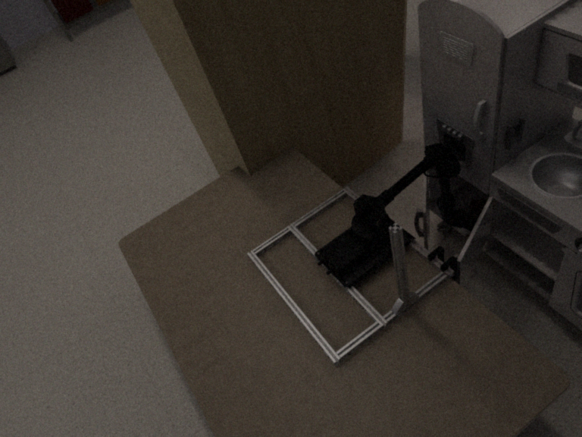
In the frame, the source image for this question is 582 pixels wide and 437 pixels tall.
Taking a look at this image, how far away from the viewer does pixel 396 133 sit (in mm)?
2043

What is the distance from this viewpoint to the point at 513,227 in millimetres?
1415

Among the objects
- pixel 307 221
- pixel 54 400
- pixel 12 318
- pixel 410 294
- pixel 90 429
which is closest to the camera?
pixel 410 294

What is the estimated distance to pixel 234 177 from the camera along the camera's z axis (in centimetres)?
167.3

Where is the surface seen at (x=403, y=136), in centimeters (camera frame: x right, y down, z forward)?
(50.6, -36.6, 211.6)

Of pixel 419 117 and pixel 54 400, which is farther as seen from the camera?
pixel 419 117

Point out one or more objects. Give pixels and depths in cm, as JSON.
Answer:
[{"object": "toy fridge", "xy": [453, 122], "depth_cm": 125.5}, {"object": "low fridge door", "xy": [426, 214], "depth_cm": 133.7}]

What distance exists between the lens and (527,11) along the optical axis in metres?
1.003

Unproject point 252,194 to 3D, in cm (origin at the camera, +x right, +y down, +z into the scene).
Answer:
(-12.9, -8.1, 159.0)

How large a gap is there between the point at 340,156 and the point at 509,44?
0.964m

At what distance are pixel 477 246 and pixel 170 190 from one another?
1.476 meters

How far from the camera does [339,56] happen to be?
5.316 feet

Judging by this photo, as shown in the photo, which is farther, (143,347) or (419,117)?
(419,117)

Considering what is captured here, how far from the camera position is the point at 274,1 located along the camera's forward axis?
136.2 centimetres

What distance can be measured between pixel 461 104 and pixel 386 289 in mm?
508

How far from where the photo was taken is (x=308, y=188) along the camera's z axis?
5.063 feet

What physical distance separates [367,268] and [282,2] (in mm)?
810

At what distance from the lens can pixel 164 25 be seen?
1380 mm
